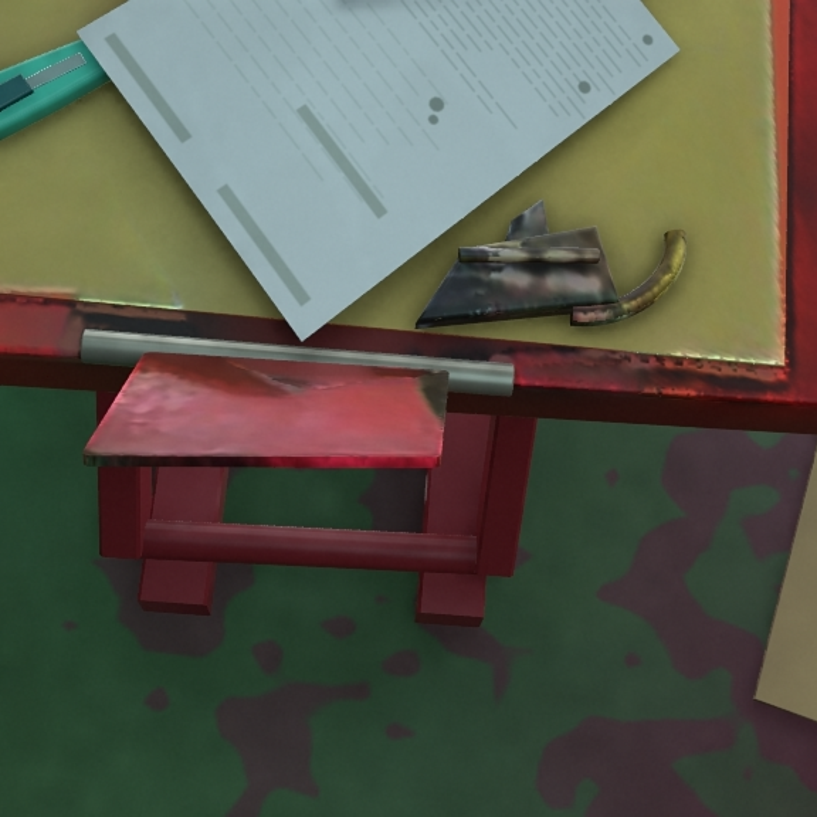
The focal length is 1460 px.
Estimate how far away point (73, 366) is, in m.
0.732
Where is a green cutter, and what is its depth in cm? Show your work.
Position in the image: (36, 90)
Opposite edges: (29, 59), (56, 111)
Size in pixels = √((56 - 29)² + (111 - 59)²) = 59 px
True size ≈ 2.9 cm
Distance = focal length × true size / size in pixels = 1460 × 2.9 / 59 = 71.8 cm
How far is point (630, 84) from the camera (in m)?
0.803
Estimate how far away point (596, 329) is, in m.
0.759
